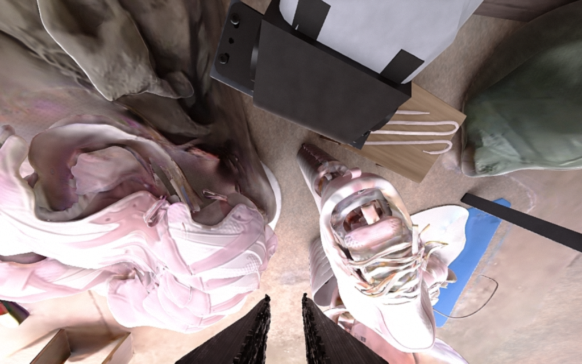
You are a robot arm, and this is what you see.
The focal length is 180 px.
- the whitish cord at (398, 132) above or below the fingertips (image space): above
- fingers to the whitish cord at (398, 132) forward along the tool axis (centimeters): 29
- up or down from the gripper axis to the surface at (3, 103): up
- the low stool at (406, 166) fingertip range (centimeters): 45
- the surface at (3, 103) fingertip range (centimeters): 37
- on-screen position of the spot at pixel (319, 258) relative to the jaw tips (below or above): above
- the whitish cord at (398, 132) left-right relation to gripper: right
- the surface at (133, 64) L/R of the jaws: left
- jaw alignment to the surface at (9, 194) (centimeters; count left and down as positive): (+21, -8)
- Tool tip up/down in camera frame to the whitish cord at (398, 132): up
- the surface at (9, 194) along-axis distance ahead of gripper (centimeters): 1
